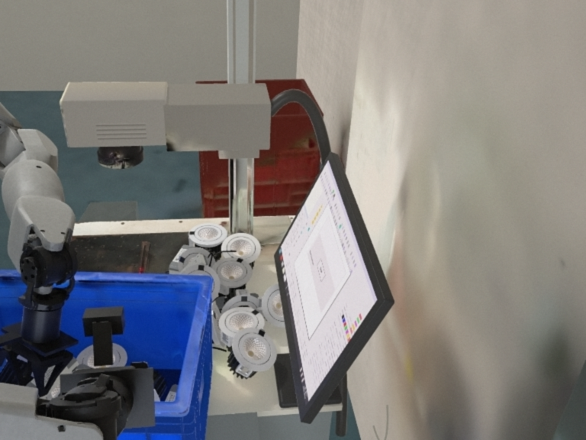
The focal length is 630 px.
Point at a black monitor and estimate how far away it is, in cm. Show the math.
Position in the image: (313, 259)
Edges: (333, 404), (335, 153)
Span in the image = sqrt((335 - 333)**2 + (404 - 153)**2) = 251 px
True span ~ 45.8 cm
Depth = focal length * true span / span in the image = 630 * 45.8 / 251 = 115.0 cm
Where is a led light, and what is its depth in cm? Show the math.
Position in the image: (243, 358)
Edges: (227, 362), (272, 340)
Span in the image = sqrt((272 - 227)**2 + (362 - 340)**2) = 50 px
True span ~ 9.3 cm
Depth = focal length * true span / span in the image = 630 * 9.3 / 50 = 117.2 cm
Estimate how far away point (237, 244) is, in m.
1.41
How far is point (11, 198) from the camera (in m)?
1.09
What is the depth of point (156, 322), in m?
1.11
